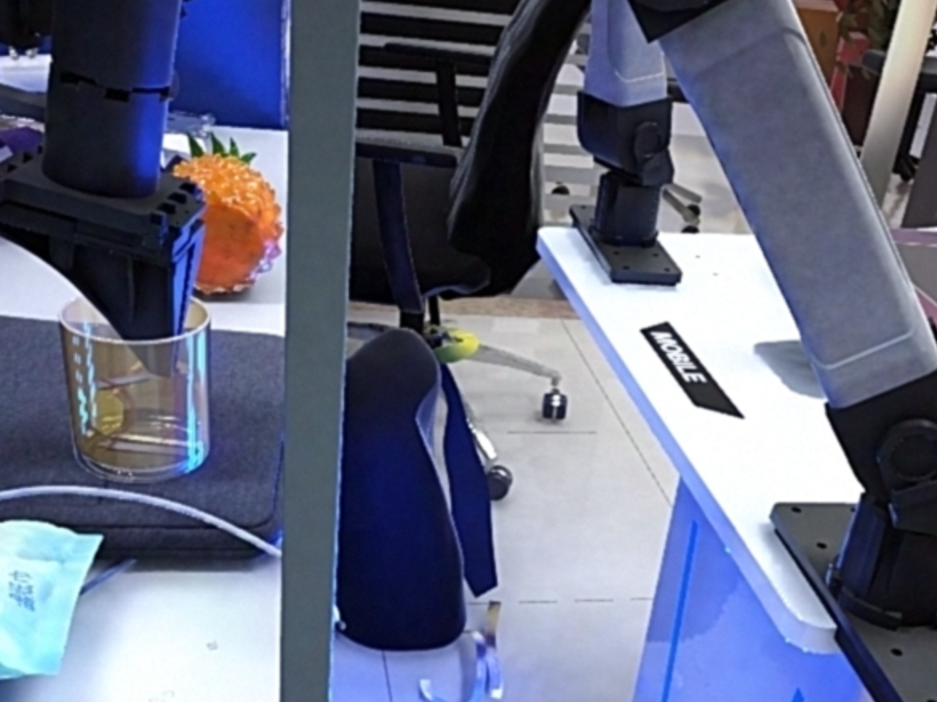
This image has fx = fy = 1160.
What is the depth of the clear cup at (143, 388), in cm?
60.5
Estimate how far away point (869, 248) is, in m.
0.535
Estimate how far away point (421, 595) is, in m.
1.676
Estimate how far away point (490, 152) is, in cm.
189.1
